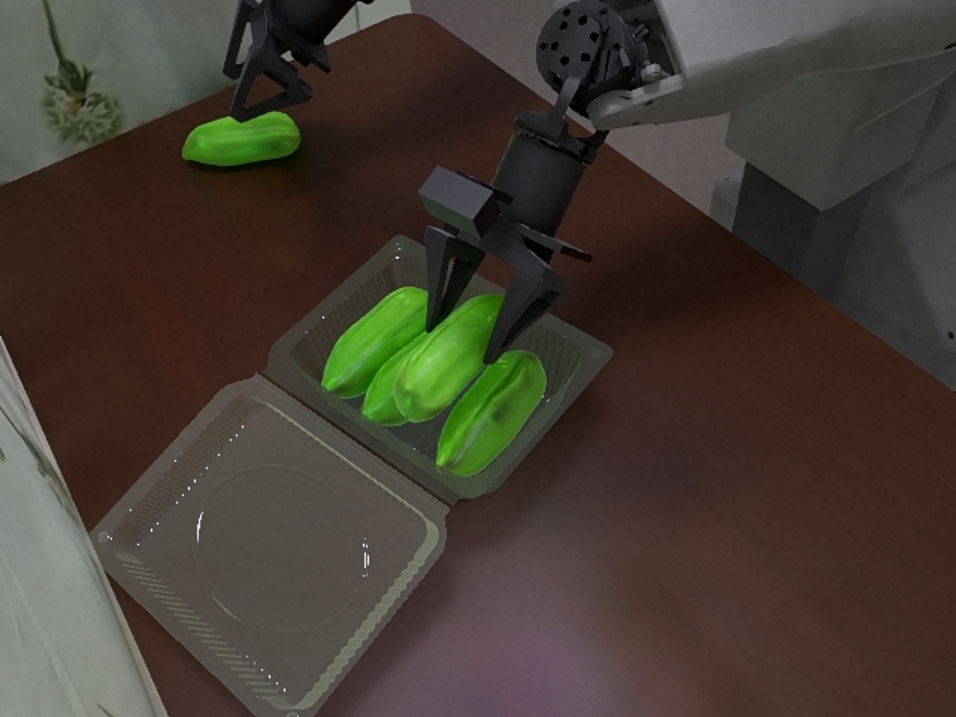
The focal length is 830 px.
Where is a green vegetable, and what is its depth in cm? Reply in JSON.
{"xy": [435, 357], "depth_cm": 58.5}
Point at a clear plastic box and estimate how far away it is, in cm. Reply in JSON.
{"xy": [263, 535], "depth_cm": 59.8}
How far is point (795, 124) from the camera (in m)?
0.933
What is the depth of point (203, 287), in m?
0.784
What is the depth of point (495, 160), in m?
0.866
